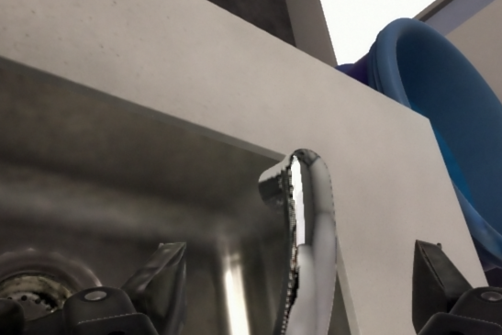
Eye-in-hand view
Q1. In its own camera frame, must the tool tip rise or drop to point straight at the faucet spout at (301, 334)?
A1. Down.

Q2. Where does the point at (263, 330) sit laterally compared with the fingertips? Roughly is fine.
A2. Left by 5 cm.

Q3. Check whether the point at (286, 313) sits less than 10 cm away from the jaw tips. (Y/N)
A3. Y.

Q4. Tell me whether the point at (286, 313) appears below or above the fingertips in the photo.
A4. Below.

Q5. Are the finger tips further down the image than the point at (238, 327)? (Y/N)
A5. N.

